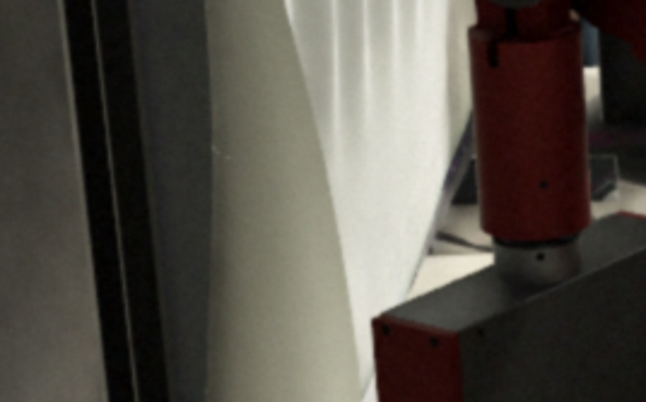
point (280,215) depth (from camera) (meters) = 1.14
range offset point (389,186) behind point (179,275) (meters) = 0.39
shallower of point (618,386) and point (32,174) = point (618,386)
